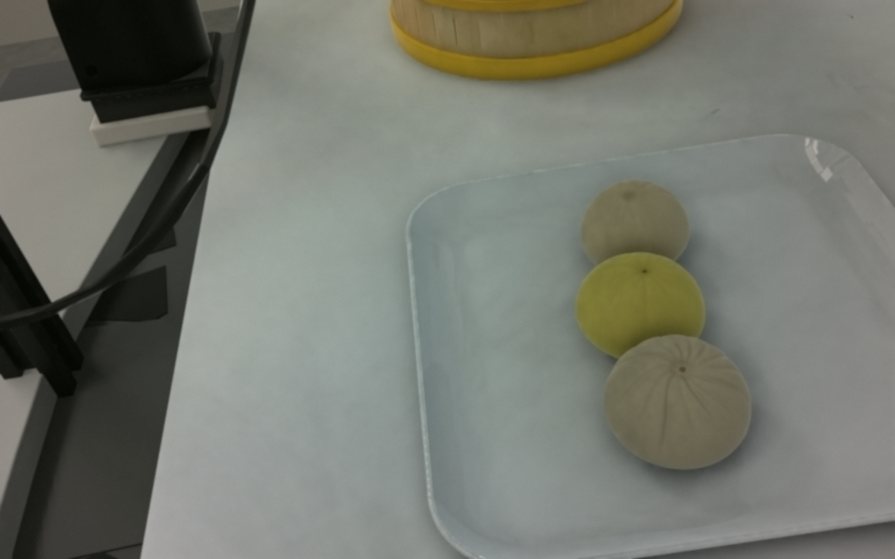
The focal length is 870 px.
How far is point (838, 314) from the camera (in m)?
0.380
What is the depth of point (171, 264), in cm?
56.4
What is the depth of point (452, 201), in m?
0.458
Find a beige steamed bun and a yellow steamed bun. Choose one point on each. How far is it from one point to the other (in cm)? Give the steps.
Beige steamed bun: at (673, 386), depth ≈ 31.4 cm
Yellow steamed bun: at (615, 306), depth ≈ 35.5 cm
Offset in the image plane ≈ 3.0 cm
Depth offset = 35.5 − 31.4 = 4.1 cm
Distance = √(offset in the image plane² + depth offset²) = √(3.0² + 4.1²) = 5.1 cm
